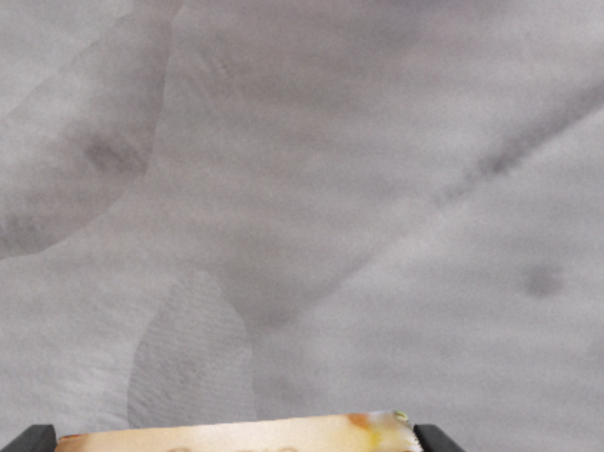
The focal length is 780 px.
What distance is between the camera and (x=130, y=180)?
0.137 m

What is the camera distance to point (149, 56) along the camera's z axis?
5.00 inches

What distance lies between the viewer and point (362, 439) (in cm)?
10.2

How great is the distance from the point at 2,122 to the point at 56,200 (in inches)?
0.65

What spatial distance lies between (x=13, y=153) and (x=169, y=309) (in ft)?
0.133

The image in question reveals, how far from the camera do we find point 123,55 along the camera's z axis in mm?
127

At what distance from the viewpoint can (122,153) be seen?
13.5 centimetres

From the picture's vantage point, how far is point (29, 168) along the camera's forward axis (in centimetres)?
13.5

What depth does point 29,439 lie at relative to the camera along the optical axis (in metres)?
0.097

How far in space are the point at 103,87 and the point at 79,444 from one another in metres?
0.058

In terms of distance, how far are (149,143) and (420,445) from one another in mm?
68

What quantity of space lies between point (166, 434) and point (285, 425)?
0.054 feet

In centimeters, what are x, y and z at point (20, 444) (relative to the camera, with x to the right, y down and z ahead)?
(-3.5, 2.7, 9.5)

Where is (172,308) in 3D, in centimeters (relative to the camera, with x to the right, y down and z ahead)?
(-2.5, 1.6, 14.8)

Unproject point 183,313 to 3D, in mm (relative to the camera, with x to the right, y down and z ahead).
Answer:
(-23, 17, 148)

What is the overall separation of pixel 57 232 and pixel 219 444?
58mm

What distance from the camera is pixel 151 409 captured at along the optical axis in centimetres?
15.8

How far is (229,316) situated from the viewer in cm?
14.9
